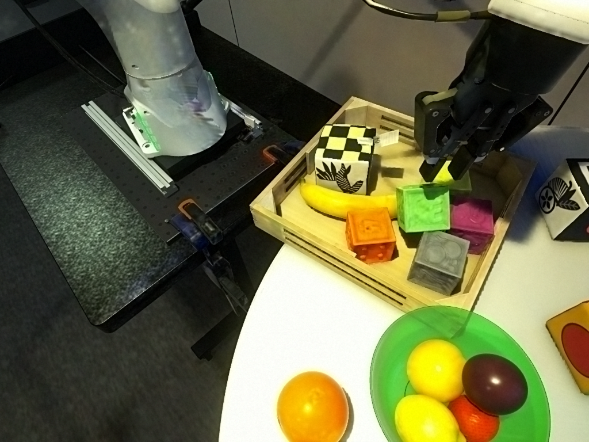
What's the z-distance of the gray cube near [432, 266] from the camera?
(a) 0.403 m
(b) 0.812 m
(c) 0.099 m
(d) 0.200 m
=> a
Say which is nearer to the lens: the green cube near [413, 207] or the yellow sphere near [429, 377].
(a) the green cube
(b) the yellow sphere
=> b
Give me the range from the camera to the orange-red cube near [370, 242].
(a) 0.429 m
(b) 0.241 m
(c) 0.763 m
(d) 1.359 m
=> a
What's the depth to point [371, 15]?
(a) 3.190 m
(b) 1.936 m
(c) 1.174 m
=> c
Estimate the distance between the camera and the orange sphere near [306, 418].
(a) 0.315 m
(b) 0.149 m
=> a
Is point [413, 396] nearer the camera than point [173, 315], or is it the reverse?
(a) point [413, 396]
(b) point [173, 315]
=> a
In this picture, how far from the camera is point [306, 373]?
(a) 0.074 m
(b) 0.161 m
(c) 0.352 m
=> c
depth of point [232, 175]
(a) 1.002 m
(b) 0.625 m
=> b
